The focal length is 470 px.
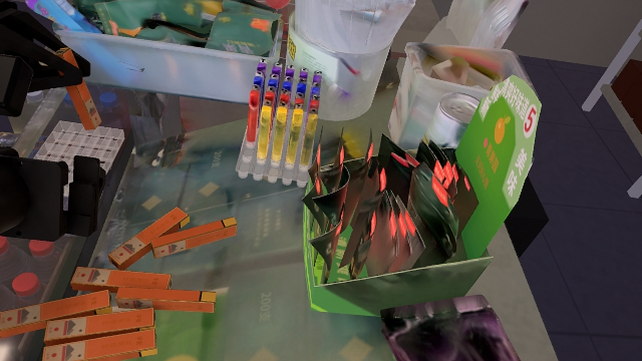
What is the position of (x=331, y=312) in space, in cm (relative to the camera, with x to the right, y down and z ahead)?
(1.0, 12.2, 42.9)

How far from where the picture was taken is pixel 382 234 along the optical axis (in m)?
0.412

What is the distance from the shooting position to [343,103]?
611 millimetres

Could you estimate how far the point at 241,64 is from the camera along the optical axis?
1.900ft

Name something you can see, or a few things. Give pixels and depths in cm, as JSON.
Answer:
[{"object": "green snack bag", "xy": [231, 36], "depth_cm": 56.6}, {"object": "orange rectangular box", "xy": [89, 111], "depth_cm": 47.5}]

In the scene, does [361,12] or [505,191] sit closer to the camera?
[505,191]

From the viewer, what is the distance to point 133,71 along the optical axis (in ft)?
1.931

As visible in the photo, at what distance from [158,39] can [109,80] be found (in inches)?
3.79

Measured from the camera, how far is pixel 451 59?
1.914 ft

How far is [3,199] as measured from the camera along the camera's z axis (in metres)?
0.335

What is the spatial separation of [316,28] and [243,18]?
0.297 feet

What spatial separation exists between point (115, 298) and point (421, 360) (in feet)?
0.862

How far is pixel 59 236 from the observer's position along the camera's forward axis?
37.7 cm

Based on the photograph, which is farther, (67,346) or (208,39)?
(208,39)

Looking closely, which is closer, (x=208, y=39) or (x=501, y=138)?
(x=501, y=138)

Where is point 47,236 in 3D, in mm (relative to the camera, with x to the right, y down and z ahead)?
(-220, 45, 375)

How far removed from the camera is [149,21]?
0.542 meters

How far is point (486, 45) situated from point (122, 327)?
1.830 feet
